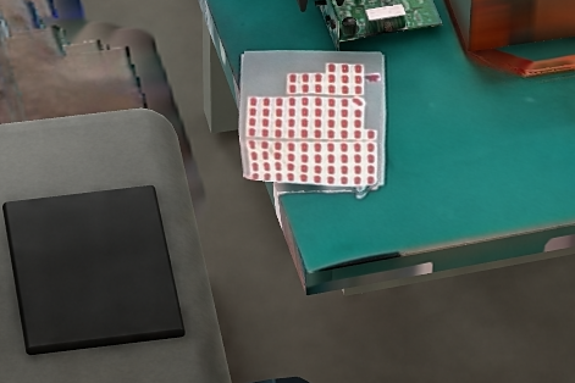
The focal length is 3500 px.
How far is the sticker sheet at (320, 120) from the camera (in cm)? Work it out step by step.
Actual span ≈ 10.7 cm
Opposite edges: (239, 118), (379, 122)
Span in the image = sqrt((379 - 239)^2 + (122 - 118)^2) = 140 px
Distance = focal length * actual span / span in the image = 3500 * 10.7 / 140 = 267.5 cm
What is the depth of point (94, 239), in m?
3.342
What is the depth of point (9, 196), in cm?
339.7
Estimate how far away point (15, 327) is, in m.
3.272
